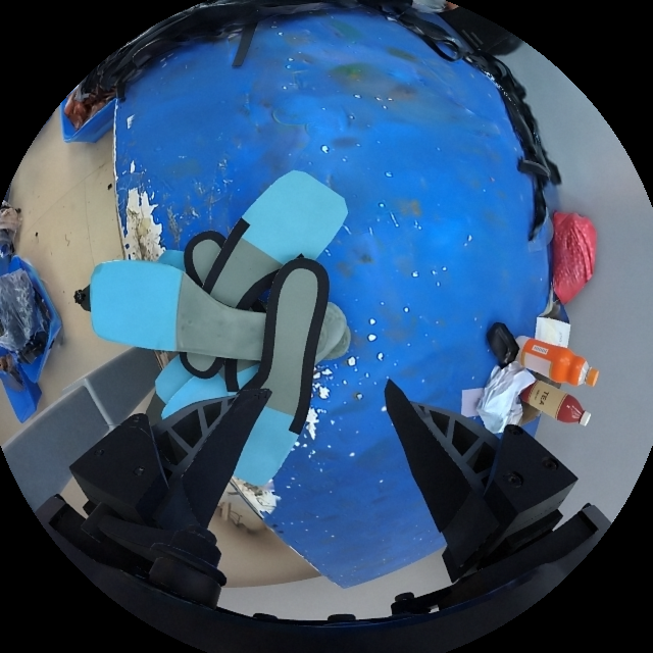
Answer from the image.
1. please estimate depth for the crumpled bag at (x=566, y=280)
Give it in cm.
36.1cm.
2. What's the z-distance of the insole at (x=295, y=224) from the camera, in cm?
20.1cm.
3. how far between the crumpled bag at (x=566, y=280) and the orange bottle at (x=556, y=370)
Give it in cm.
26.2cm.
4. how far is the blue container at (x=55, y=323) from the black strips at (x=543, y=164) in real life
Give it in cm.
190.0cm.
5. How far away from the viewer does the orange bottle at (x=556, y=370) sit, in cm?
28.8cm.
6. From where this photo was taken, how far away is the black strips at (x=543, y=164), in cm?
30.6cm.
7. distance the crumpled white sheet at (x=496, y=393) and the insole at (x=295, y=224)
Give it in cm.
47.4cm.
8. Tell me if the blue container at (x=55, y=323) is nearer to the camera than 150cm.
Yes.
